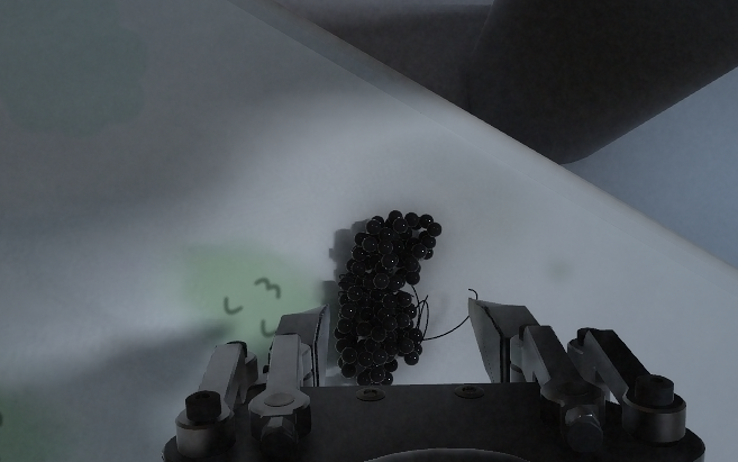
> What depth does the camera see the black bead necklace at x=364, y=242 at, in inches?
10.7
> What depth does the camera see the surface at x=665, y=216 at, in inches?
21.4
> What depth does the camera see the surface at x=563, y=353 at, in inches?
5.6
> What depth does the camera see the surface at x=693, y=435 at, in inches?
4.8
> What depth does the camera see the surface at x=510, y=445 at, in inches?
4.7
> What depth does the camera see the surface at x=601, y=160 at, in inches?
21.6
